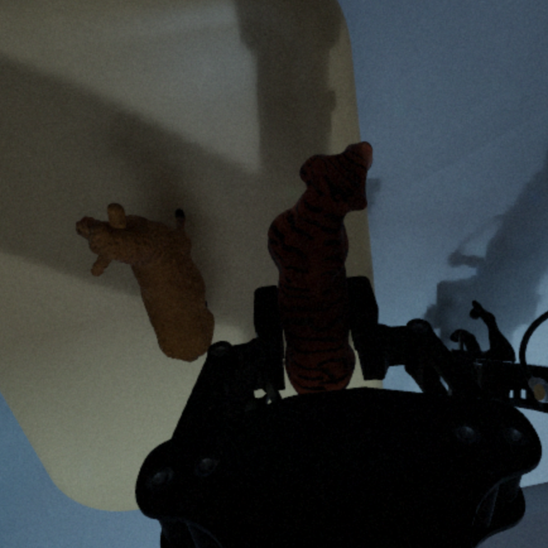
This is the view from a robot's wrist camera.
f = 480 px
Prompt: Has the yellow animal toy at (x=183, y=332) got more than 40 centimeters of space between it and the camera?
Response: No.

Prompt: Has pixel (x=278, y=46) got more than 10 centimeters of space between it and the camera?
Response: Yes.

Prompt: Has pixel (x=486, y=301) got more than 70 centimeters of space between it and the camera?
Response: No.

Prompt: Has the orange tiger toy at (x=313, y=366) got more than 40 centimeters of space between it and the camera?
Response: No.

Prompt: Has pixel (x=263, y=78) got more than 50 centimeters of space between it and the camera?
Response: No.

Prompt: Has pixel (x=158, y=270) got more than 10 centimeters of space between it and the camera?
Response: Yes.

